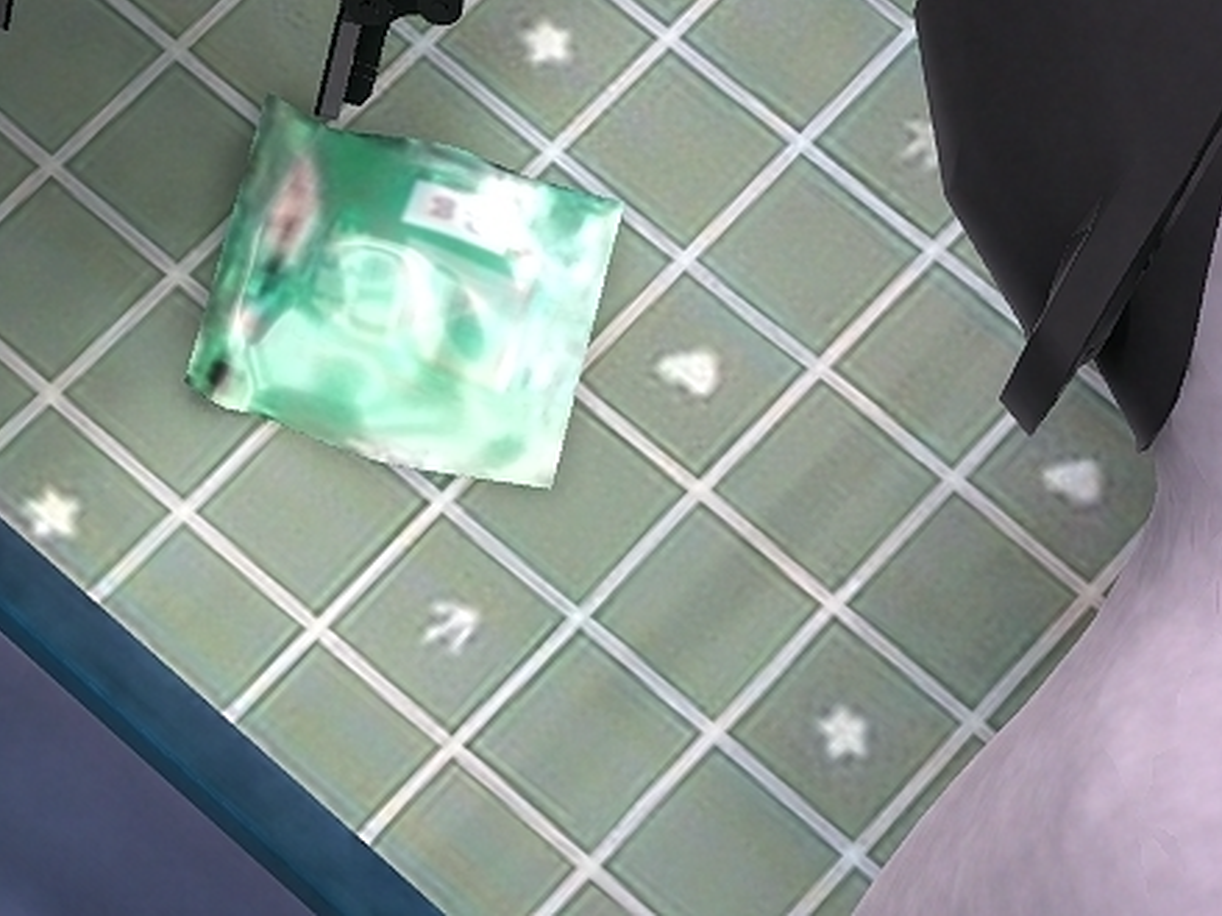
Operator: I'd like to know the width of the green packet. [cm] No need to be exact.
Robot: Approx. 10 centimeters.
